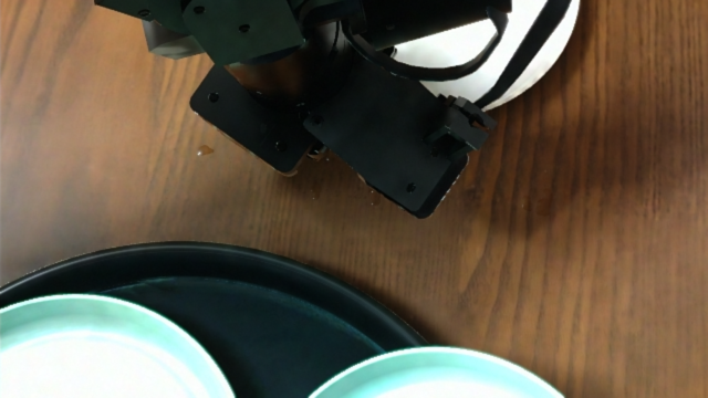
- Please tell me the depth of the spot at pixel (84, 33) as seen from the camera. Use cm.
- 64.7 cm
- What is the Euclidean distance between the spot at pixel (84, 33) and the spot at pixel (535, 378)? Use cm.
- 33.3 cm
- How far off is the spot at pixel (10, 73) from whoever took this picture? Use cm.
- 63.7 cm
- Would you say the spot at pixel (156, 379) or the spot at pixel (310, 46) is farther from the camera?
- the spot at pixel (156, 379)
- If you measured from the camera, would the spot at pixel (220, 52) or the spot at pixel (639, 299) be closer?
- the spot at pixel (220, 52)
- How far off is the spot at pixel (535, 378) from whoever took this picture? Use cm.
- 52.8 cm
